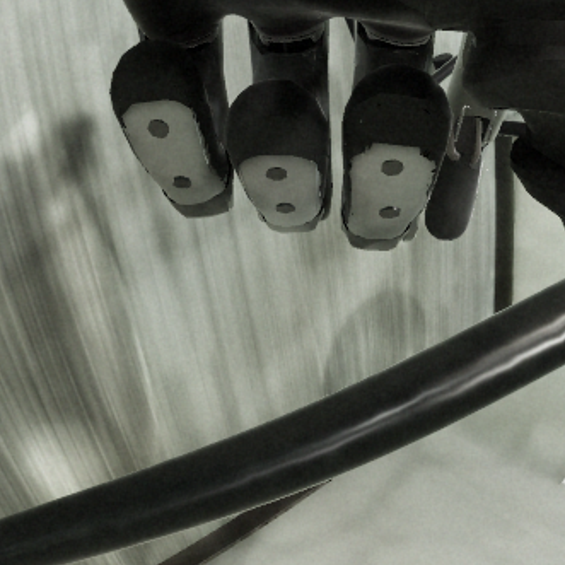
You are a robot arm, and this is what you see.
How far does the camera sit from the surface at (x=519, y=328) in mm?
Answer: 132
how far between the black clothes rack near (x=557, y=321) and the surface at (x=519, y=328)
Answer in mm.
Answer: 10
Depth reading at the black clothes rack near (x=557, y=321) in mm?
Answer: 129
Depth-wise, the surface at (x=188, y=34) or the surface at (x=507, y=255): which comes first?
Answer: surface at (x=188, y=34)
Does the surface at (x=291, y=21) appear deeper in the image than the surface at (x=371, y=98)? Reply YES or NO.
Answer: YES
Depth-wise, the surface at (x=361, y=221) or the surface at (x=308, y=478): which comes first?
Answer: surface at (x=361, y=221)
